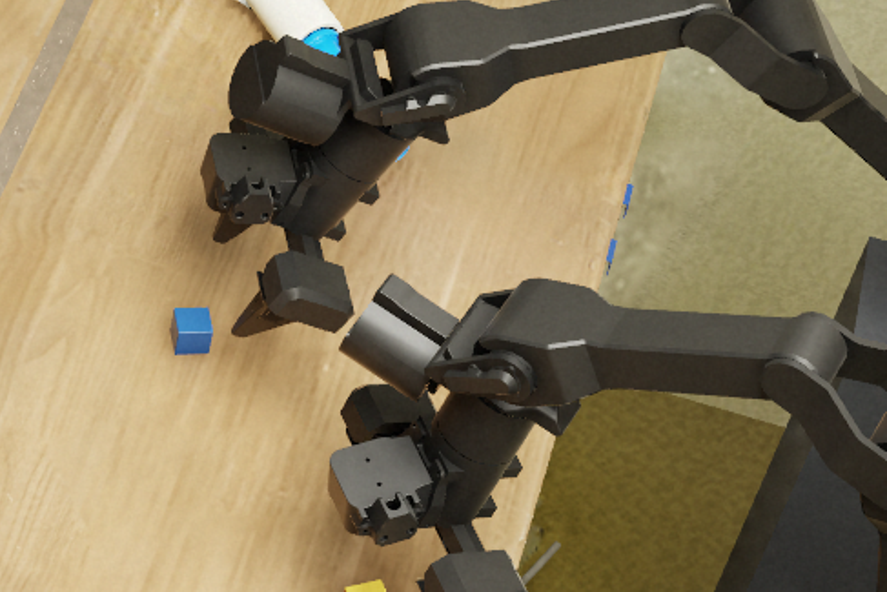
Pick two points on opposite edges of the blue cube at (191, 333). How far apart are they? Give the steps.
Actual span ≈ 3.4 cm
Edge pixels: (191, 307), (191, 354)
Span in pixels = 354 − 307 = 47 px
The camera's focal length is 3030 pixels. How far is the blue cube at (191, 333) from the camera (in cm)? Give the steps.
Distance = focal length × actual span ÷ span in pixels = 3030 × 3.4 ÷ 47 = 219.2 cm
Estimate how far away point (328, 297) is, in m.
2.076
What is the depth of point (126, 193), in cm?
230.8
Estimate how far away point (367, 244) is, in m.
2.311
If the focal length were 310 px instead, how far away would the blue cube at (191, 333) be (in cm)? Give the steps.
Distance = focal length × actual span ÷ span in pixels = 310 × 3.4 ÷ 47 = 22.4 cm
